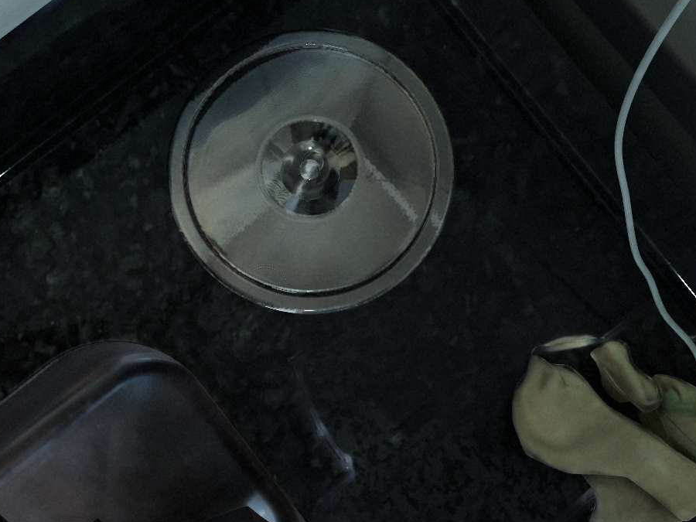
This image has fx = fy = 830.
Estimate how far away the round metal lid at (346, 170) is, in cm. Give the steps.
Physical size ≈ 20.3 cm
Edges: (185, 170), (435, 170)
Apparent size = 435 - 185 = 250 px
Depth = focal length · physical size / apparent size = 830 · 20.3 / 250 = 67.4 cm
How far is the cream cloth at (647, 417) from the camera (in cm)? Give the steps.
Physical size ≈ 10.2 cm
Edges: (582, 476), (687, 382)
Apparent size = √((687 - 582)² + (476 - 382)²) = 141 px
Depth = focal length · physical size / apparent size = 830 · 10.2 / 141 = 60.0 cm
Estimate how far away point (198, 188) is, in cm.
67.4
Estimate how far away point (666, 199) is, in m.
0.648
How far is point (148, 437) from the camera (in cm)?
82.7
